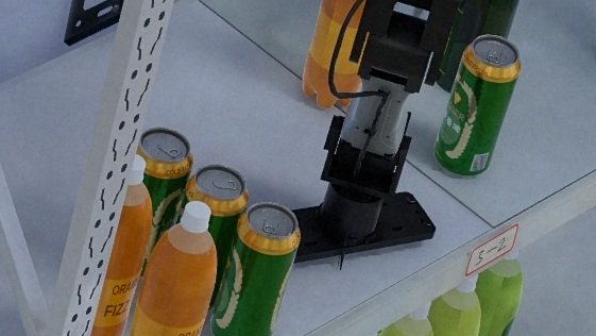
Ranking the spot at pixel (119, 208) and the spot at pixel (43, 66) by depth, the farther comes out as the spot at pixel (43, 66).
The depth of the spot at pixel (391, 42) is 372 cm.
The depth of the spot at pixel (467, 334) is 444 cm.
